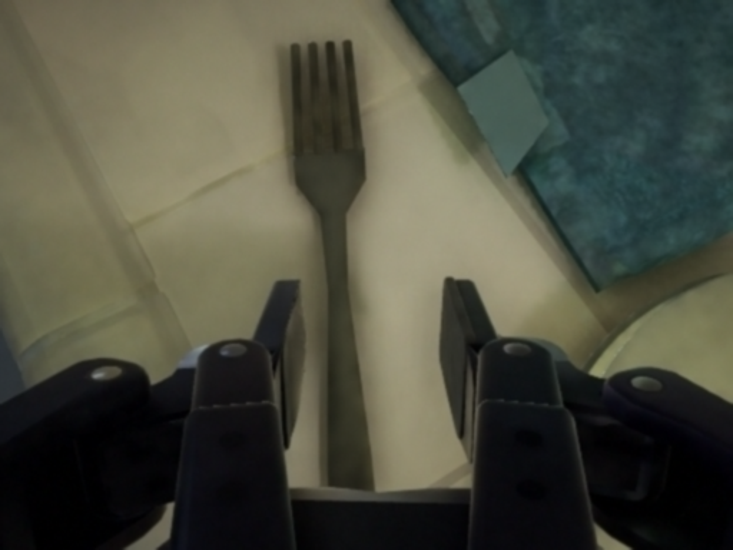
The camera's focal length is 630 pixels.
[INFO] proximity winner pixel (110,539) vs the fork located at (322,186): pixel (110,539)
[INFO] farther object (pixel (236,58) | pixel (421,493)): pixel (236,58)
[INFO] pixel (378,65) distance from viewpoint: 8.4 in
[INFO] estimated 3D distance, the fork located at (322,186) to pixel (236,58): 2.4 in
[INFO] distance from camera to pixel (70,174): 7.9 in
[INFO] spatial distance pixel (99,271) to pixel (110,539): 4.3 in
